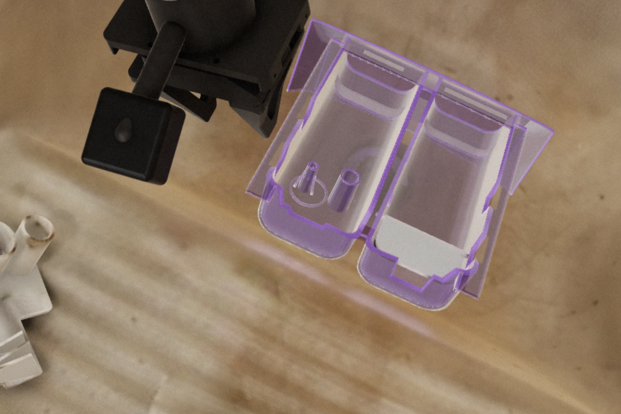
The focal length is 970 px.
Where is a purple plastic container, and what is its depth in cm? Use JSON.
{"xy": [435, 169], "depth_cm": 81.4}
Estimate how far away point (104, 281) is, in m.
0.601
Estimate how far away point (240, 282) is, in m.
0.629
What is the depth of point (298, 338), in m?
0.617
